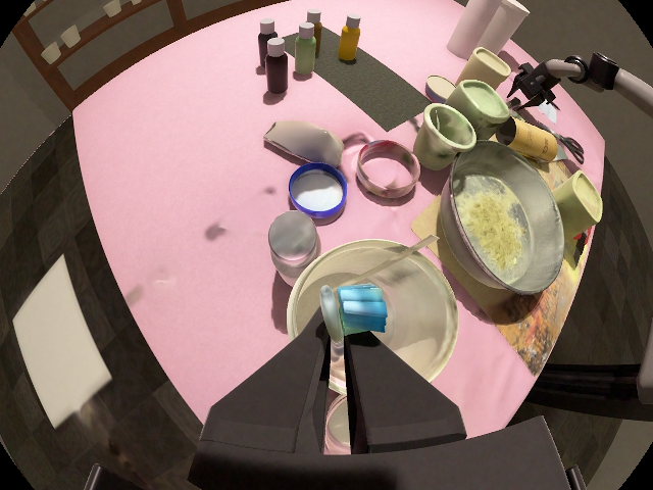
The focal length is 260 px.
Can you tell how far the pale green round container located at (432, 145) is from the camera? Reply in plain English. -> The distance between the lens and the pale green round container located at (432, 145) is 31.3 cm.
Tell me the distance between the camera and the yellow bottle located at (352, 29). Reply in plain English. -> The distance between the camera and the yellow bottle located at (352, 29) comes out to 35.5 cm.
From where this photo was taken, how far away is the grey metal bowl located at (491, 163)? Reply in plain English. -> The distance from the camera to the grey metal bowl located at (491, 163) is 35.4 cm.
What's the distance between the grey metal bowl located at (491, 163) and the black bottle located at (278, 72)? Reply in plain English. -> The grey metal bowl located at (491, 163) and the black bottle located at (278, 72) sit about 36.4 cm from each other.
camera to the blue lid located at (325, 193) distance pls
Reply in plain English. -> The distance between the camera and the blue lid located at (325, 193) comes out to 32.7 cm.
